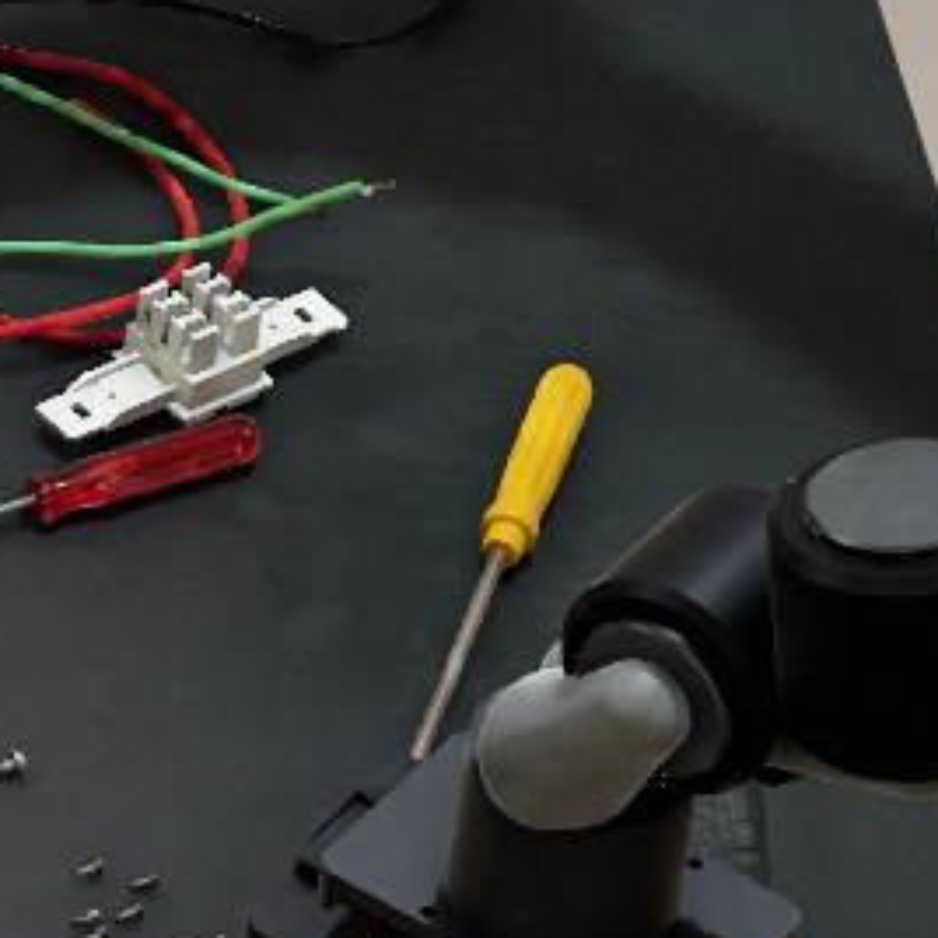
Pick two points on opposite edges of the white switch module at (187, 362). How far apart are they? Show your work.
True size: about 4.0 cm
Opposite edges: (140, 303), (225, 409)
Apparent size = sqrt((225 - 140)^2 + (409 - 303)^2) = 136 px
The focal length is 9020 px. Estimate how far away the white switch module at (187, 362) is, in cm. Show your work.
Distance = focal length * true size / apparent size = 9020 * 4.0 / 136 = 265.3 cm
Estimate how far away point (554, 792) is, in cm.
210.6
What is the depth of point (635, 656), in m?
2.076
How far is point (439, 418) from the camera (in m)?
2.662
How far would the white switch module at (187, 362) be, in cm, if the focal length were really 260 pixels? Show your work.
Distance = focal length * true size / apparent size = 260 * 4.0 / 136 = 7.6 cm
